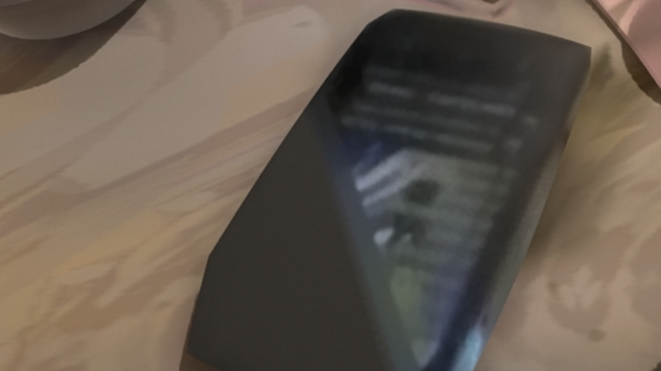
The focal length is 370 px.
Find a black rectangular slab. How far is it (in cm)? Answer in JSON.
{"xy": [378, 321], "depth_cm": 10.3}
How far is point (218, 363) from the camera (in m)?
0.103
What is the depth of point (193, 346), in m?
0.105
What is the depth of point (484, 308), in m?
0.103
